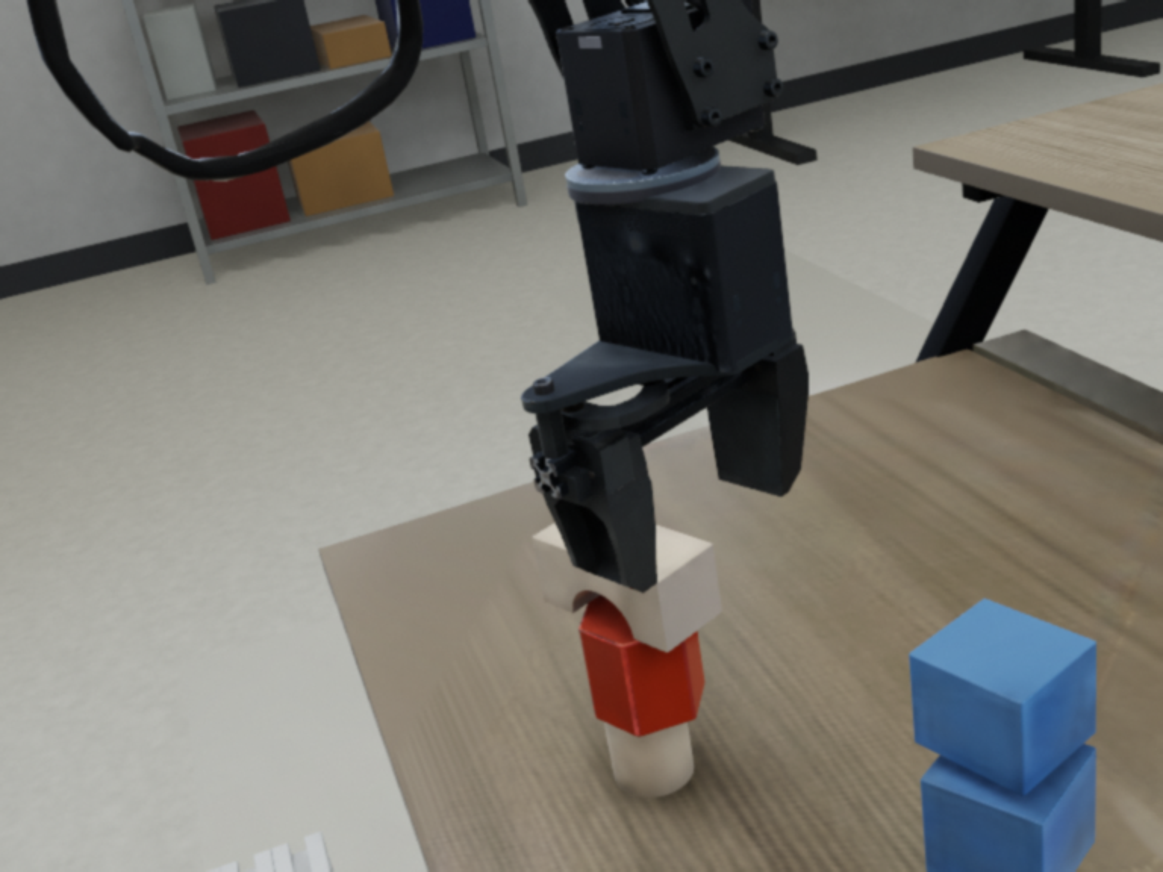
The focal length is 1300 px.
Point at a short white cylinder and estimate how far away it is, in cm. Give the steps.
Location: (670, 763)
Opposite edges: (611, 759), (693, 759)
Size in pixels = 693 - 611 = 82 px
Physical size ~ 3.1 cm
Depth = focal length * physical size / size in pixels = 1300 * 3.1 / 82 = 49.1 cm
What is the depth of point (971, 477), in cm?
66.4
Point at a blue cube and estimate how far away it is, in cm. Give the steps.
Location: (1033, 710)
Opposite edges: (916, 647), (1092, 735)
Size in pixels = sqrt((1092 - 916)**2 + (735 - 647)**2) = 197 px
Physical size ~ 4.6 cm
Depth = focal length * physical size / size in pixels = 1300 * 4.6 / 197 = 30.4 cm
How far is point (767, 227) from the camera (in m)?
0.320
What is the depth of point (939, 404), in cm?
74.6
